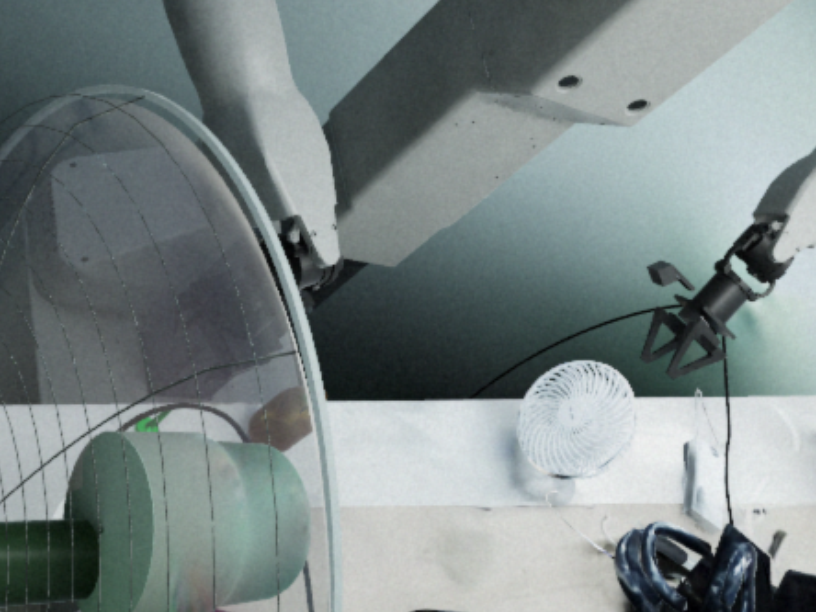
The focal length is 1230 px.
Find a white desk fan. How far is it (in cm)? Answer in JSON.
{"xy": [574, 425], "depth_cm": 166.5}
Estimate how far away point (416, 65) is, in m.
1.55
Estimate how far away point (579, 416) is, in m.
1.67
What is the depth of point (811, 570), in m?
2.14
